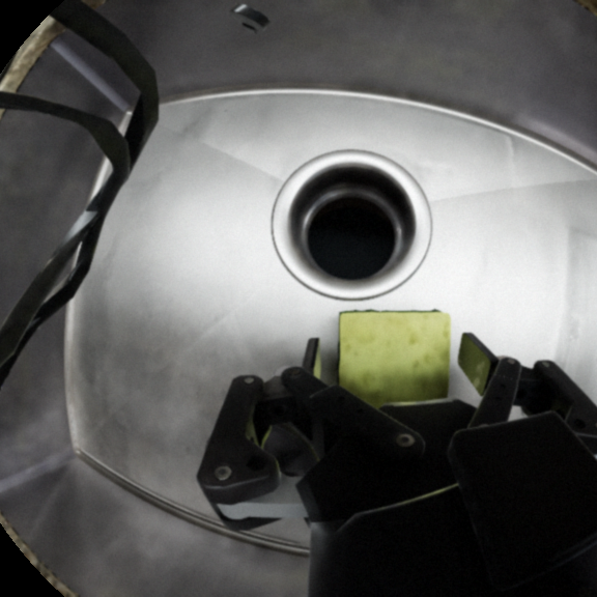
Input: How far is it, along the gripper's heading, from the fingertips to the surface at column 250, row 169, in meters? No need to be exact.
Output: 0.06 meters
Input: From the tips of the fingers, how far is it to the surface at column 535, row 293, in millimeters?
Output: 123 millimeters
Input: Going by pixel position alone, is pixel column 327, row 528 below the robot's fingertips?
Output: yes
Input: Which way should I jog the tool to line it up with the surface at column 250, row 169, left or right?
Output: left
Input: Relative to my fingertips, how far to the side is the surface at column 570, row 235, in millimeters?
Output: right: 167 millimeters
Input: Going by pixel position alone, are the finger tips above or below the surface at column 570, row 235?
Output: below
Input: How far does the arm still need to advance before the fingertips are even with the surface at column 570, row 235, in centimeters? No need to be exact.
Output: 3 centimeters
